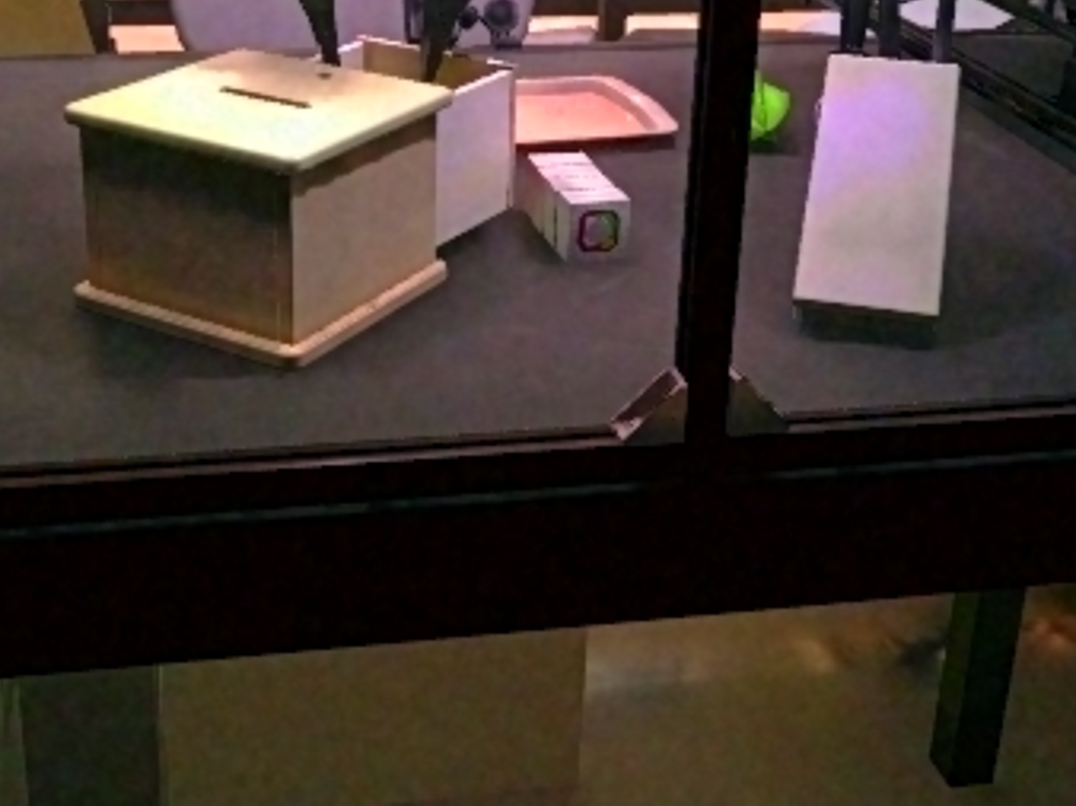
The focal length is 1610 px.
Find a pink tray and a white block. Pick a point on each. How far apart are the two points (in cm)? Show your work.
Pink tray: pixel (587, 119), depth ≈ 121.1 cm
White block: pixel (889, 221), depth ≈ 85.4 cm
Gap in the image plane ≈ 15.4 cm
Depth gap = 121.1 - 85.4 = 35.7 cm
Total distance = √(gap in the image plane² + depth gap²) = √(15.4² + 35.7²) = 38.9 cm
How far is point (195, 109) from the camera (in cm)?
83.3
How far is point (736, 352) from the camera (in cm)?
84.2
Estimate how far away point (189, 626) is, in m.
0.725
